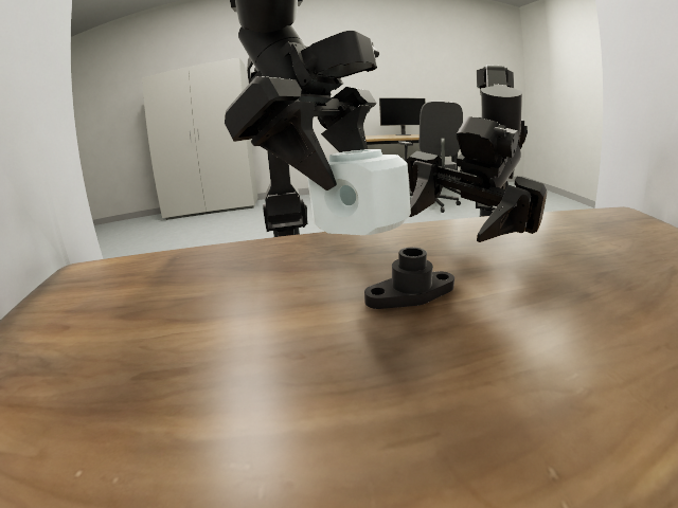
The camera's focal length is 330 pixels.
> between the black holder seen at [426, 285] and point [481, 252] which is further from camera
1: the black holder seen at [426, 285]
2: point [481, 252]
2
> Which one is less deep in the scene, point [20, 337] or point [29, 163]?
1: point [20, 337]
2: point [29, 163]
1
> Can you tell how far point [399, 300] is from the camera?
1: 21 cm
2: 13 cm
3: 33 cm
3
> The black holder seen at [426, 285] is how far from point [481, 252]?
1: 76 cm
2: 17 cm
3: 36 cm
2
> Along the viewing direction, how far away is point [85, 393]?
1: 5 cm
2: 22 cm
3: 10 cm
2
